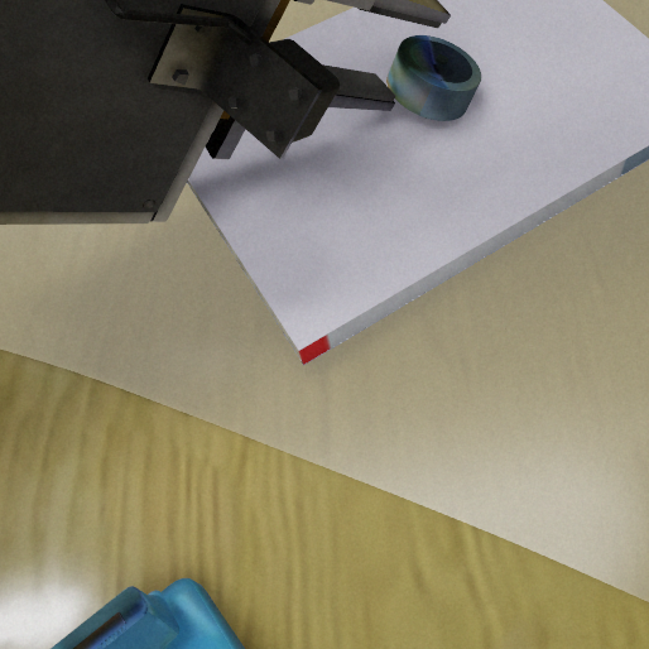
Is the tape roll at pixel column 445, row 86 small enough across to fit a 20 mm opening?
No.
